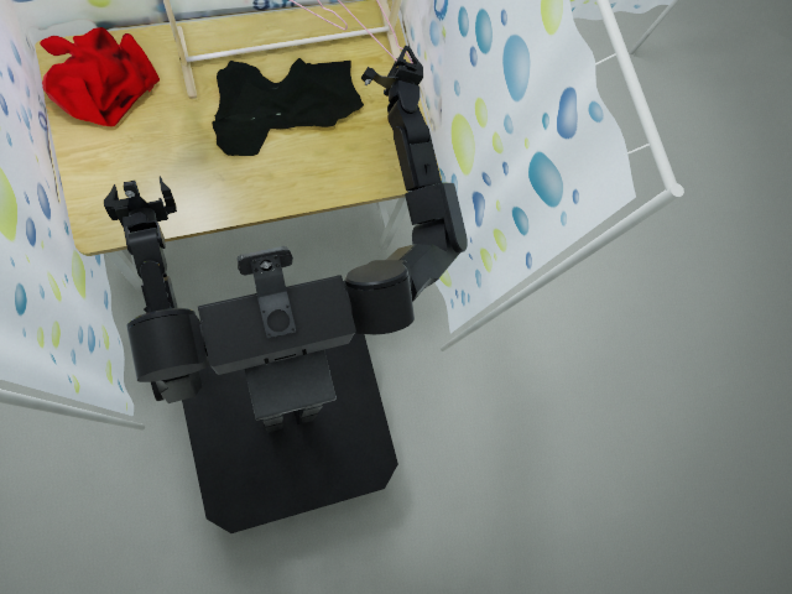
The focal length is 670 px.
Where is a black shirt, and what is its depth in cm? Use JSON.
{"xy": [243, 93], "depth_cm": 179.7}
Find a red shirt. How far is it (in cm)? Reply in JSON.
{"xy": [86, 82], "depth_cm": 165.8}
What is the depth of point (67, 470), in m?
2.211
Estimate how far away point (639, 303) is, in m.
2.688
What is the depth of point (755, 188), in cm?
290.5
